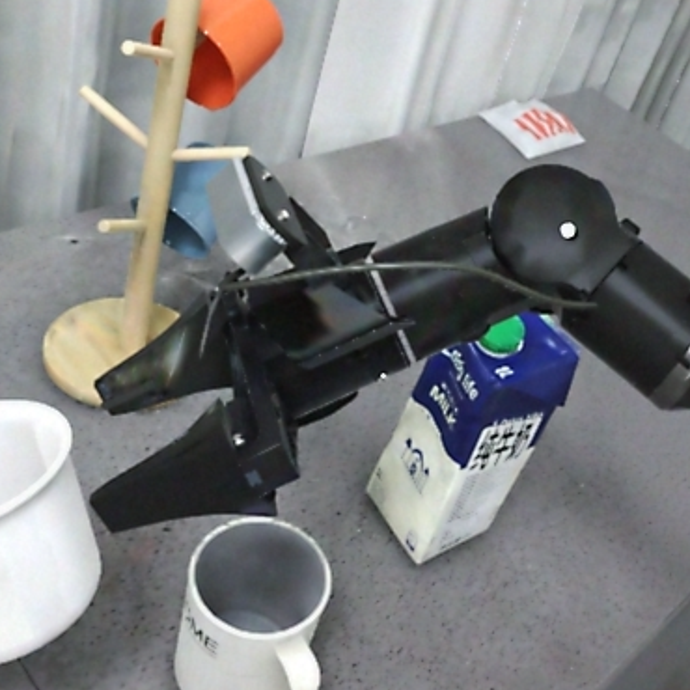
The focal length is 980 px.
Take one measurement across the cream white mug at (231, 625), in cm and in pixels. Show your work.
Real size ~ 7.5 cm
Endpoints: (183, 618), (311, 638)
Apparent size = sqrt((311 - 183)**2 + (638 - 618)**2) = 130 px
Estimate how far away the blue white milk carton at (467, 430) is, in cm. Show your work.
Real size ~ 10.1 cm
Endpoints: (410, 394), (523, 465)
Apparent size = sqrt((523 - 410)**2 + (465 - 394)**2) = 133 px
Depth = focal length * real size / apparent size = 980 * 10.1 / 133 = 74.4 cm
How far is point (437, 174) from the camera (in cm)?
120.5
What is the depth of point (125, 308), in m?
0.78
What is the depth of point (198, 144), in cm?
78.3
